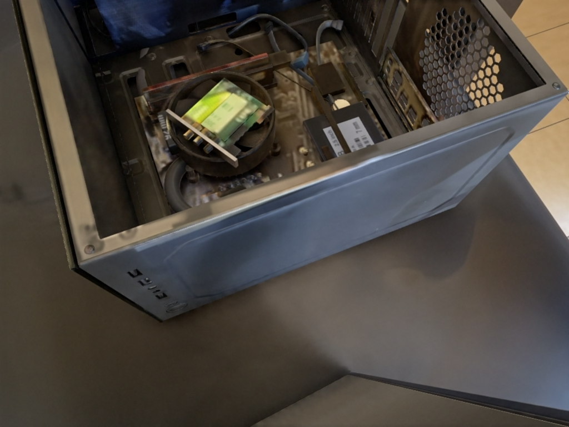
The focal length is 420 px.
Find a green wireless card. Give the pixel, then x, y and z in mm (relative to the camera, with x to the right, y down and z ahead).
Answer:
(225,117), at (-55, -89, 390)

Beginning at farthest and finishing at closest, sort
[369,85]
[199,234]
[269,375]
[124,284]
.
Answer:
[369,85] → [269,375] → [124,284] → [199,234]

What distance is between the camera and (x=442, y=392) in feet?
0.504

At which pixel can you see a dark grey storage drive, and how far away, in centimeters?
(363, 128), 45.1 centimeters

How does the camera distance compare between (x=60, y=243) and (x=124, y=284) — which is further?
(x=60, y=243)

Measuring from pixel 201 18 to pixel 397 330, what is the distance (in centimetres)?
41.2

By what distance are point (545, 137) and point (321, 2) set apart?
1.271 metres

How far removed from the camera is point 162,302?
33.2cm

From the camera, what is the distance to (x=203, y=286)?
0.341 m

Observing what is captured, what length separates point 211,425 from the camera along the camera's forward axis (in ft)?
1.222

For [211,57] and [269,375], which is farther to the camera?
[211,57]

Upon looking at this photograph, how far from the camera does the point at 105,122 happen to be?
0.456 meters

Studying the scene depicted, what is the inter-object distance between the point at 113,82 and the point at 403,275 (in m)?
0.388

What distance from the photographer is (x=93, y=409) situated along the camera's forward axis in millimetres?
377

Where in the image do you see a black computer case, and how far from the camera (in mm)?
(88, 89), 424 mm

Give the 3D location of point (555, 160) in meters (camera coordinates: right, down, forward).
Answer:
(0.931, -0.182, 1.438)

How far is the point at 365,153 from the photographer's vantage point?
9.76 inches

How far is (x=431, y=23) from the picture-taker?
37.4 cm

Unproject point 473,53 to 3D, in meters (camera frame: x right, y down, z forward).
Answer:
(0.152, -0.129, 0.337)

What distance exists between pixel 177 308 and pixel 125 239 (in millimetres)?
160
